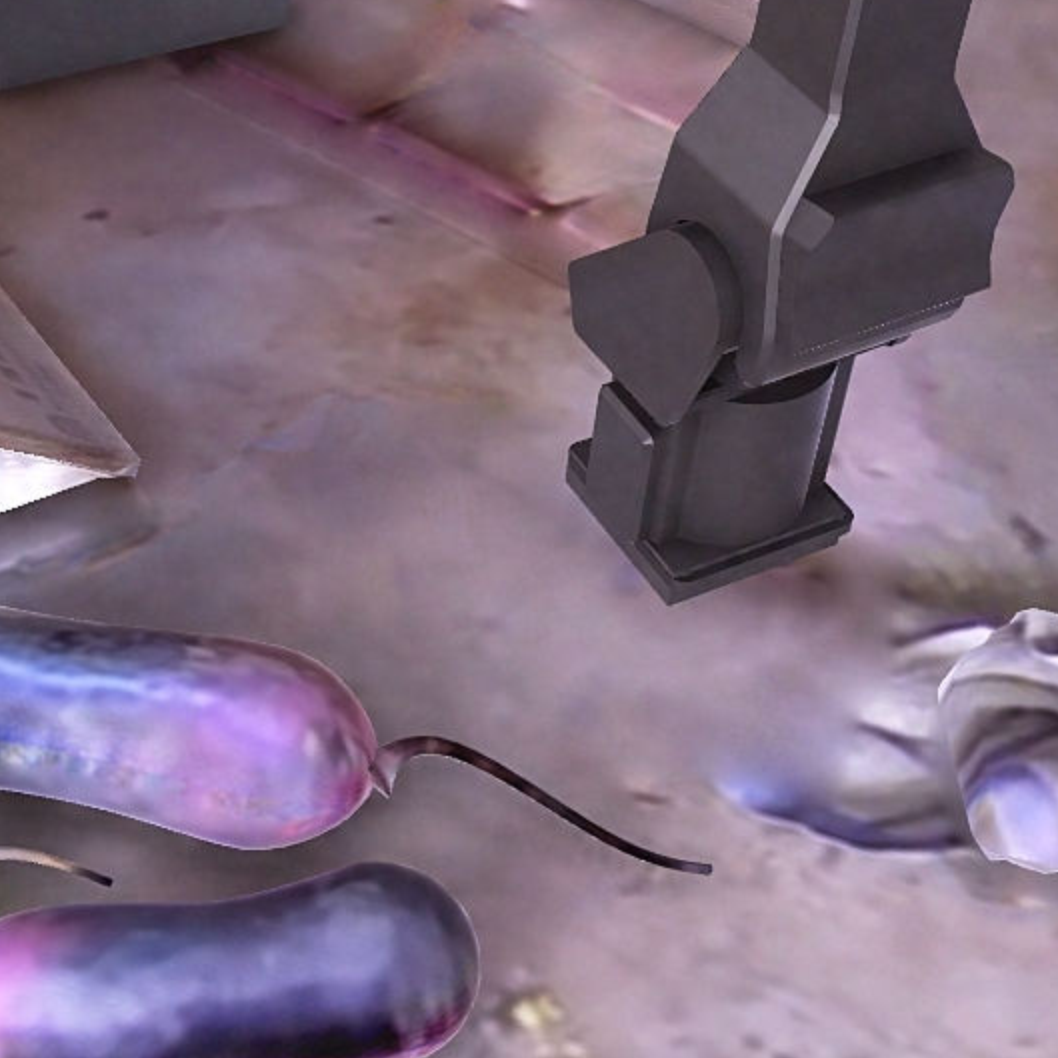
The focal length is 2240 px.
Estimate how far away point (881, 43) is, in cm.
52.1
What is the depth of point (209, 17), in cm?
100.2
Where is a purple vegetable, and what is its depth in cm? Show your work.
Pixel: (223, 733)
Opposite edges: (229, 845), (274, 644)
Apparent size = √((274 - 229)² + (845 - 644)²) = 206 px
Physical size ≈ 6.4 cm
Depth = focal length · physical size / apparent size = 2240 · 6.4 / 206 = 69.6 cm
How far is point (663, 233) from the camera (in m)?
0.57
